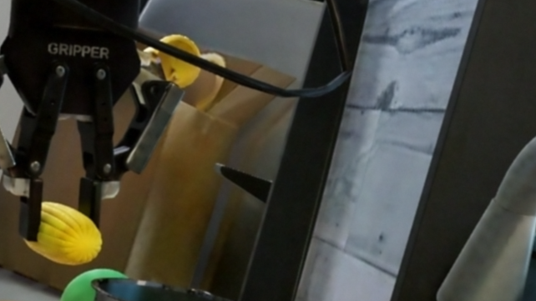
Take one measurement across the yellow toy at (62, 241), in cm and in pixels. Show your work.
Actual span ≈ 3.3 cm
Edge pixels: (53, 260), (78, 211)
Span in pixels = sqrt((78 - 53)^2 + (260 - 211)^2) = 55 px
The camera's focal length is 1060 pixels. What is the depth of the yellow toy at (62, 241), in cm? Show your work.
Distance from the camera = focal length * actual span / span in pixels = 1060 * 3.3 / 55 = 63.6 cm
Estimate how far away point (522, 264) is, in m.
0.478
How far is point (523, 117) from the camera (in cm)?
56.5
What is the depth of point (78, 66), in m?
0.613
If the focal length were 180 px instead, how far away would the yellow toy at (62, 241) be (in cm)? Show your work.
Distance from the camera = focal length * actual span / span in pixels = 180 * 3.3 / 55 = 10.8 cm
